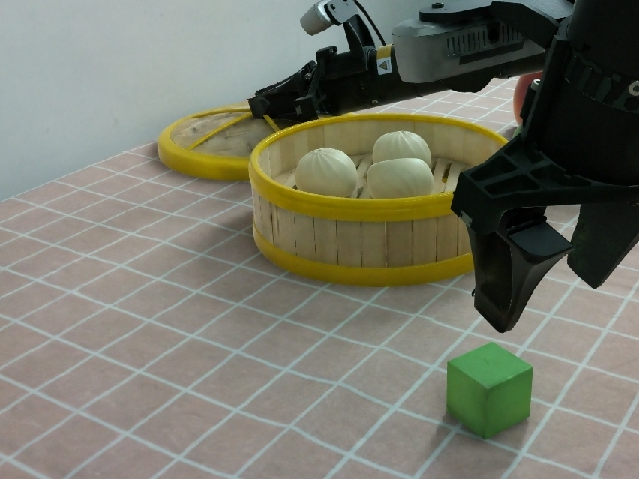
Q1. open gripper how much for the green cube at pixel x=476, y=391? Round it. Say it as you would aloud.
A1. Two inches.

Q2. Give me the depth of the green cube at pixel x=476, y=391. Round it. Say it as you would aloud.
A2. Eighteen inches.

